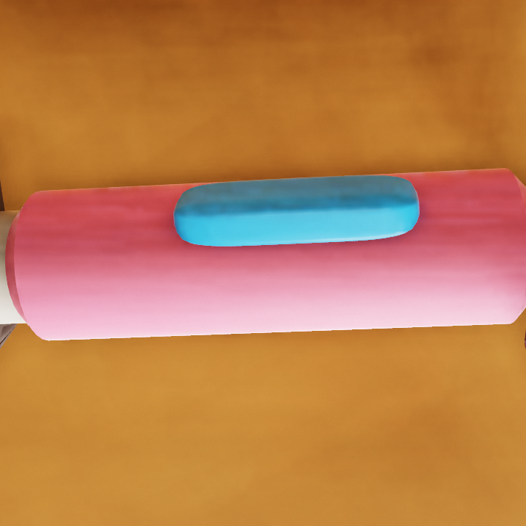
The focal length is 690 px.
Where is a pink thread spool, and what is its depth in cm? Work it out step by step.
Location: (194, 229)
Edge pixels: (271, 179), (278, 332)
Span in the image = √((278 - 271)² + (332 - 179)²) = 153 px
Real span ≈ 1.6 cm
Distance from the camera = focal length · real span / span in the image = 690 · 1.6 / 153 = 7.2 cm
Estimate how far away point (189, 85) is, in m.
0.086
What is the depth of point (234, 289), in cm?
6.7
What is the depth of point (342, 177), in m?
0.069
